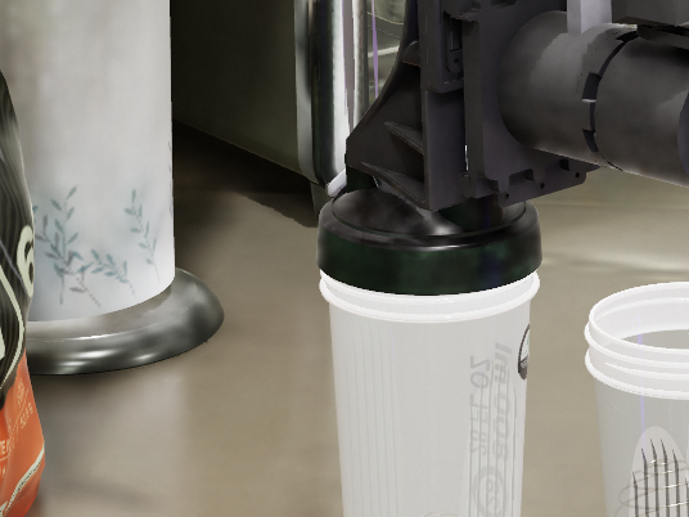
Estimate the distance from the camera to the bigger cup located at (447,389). approx. 6.9 feet
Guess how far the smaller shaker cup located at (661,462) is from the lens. approx. 7.2 feet
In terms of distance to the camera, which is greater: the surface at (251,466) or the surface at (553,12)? the surface at (251,466)
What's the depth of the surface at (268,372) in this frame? approx. 8.3 feet
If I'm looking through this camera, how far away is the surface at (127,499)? approx. 7.8 feet
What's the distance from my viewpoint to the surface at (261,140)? approx. 9.0 feet
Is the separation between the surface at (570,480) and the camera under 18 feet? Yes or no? yes
